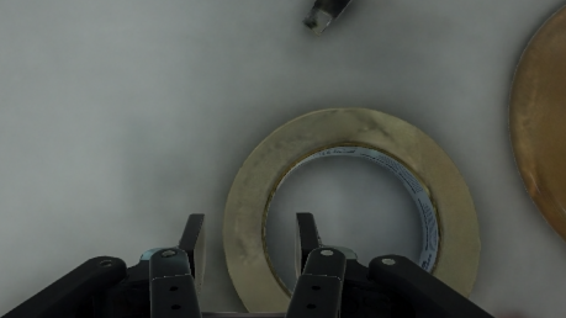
**Which has more distance from the camera: the cream tape roll at (254, 287) or the spot at (25, 47)?**
spot at (25, 47)

**What is the distance between the camera and the spot at (339, 211), in cm? Just the number.**
26.1

**How far does the camera sit from the spot at (439, 233), in cm? Just the number.**
23.8

**How far from the camera would you say the spot at (483, 266) is, in cm? Just the number.**
26.0

**What's the depth to the spot at (123, 254), in cm? Just the number.**
25.3

**Tell me how far into the scene the spot at (65, 236) sits, measured from the camera. (in cm) Just the number.**
25.3

**Checking: how far is the spot at (57, 154) from my camera right now, in cm? Just the number.**
25.9

